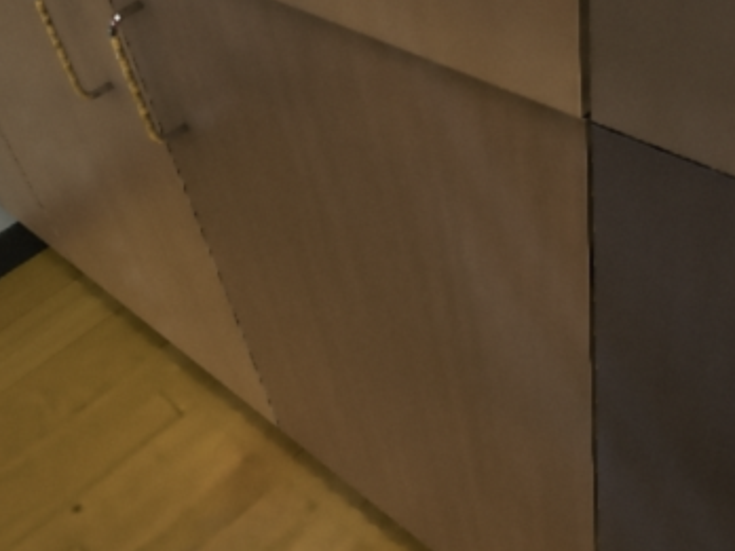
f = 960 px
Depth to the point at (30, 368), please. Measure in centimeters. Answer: 133.5
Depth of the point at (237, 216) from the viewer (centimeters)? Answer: 76.6
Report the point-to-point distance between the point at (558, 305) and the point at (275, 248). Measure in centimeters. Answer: 30.0
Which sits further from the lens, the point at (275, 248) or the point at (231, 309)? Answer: point at (231, 309)
